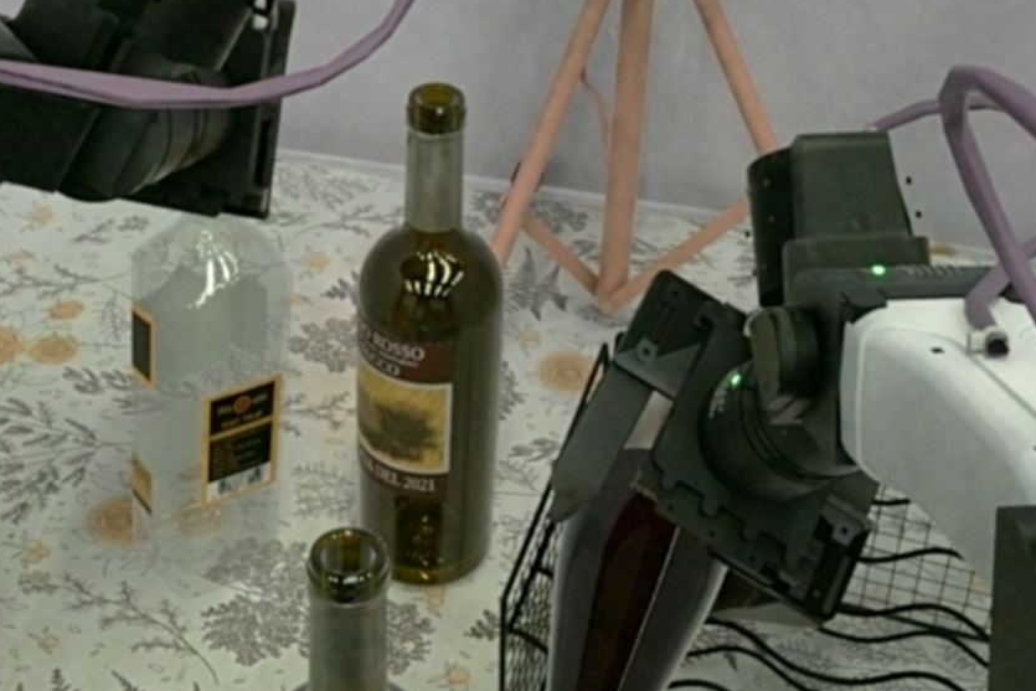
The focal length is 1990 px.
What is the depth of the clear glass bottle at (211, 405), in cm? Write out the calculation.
Physical size ~ 7.9 cm
Edge pixels: (133, 405), (285, 405)
Apparent size = 285 - 133 = 152 px
Depth = focal length * physical size / apparent size = 1990 * 7.9 / 152 = 103.4 cm
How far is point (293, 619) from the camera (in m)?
1.050
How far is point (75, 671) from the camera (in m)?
1.018
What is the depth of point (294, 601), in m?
1.061
